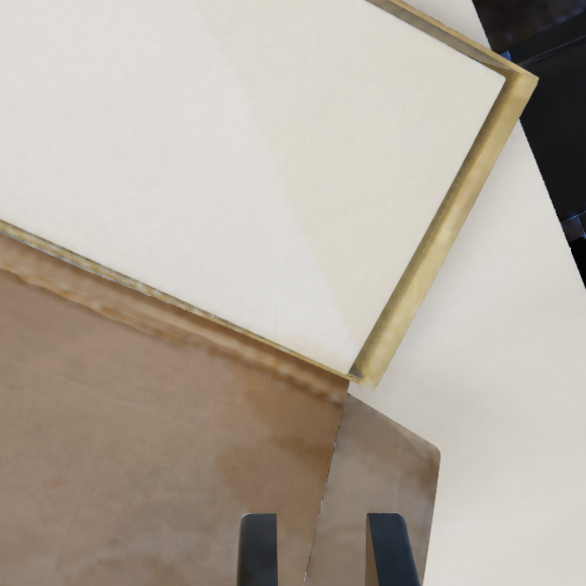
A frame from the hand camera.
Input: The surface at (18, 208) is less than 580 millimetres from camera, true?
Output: Yes.
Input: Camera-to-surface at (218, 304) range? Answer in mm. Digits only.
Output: 340
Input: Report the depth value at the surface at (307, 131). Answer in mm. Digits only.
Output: 325
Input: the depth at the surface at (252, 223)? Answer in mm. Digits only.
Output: 333
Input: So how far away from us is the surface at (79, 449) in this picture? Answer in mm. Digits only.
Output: 299
